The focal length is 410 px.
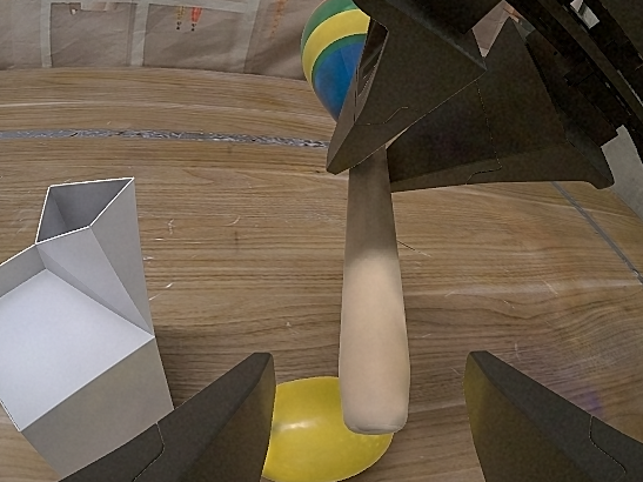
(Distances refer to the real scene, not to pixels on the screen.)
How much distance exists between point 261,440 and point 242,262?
0.856ft

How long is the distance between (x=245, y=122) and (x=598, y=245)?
529 millimetres

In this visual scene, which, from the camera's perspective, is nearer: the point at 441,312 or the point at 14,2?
the point at 441,312

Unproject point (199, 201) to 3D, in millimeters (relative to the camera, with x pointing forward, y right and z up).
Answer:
(379, -116, 37)

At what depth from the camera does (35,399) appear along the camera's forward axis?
129 mm

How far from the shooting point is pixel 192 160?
43.2 centimetres

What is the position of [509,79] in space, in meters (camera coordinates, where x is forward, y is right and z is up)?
(0.102, 0.052, 0.046)

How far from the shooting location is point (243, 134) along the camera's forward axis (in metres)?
0.50

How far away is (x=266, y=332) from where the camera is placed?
0.28 metres

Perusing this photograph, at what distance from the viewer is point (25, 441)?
0.18 meters

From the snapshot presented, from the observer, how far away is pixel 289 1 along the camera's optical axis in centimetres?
61.1

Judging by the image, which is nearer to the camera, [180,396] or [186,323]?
[180,396]

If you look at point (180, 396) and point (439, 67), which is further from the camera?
point (180, 396)

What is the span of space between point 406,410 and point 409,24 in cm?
7.8

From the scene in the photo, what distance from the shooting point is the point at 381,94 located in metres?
0.09

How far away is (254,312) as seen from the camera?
0.29 meters

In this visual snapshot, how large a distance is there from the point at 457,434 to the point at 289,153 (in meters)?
0.36

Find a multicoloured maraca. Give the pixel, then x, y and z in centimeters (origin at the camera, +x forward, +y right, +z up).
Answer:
(373, 354), at (8.8, 1.1, -2.5)

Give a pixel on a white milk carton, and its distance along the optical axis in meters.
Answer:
(74, 392), 0.141 meters
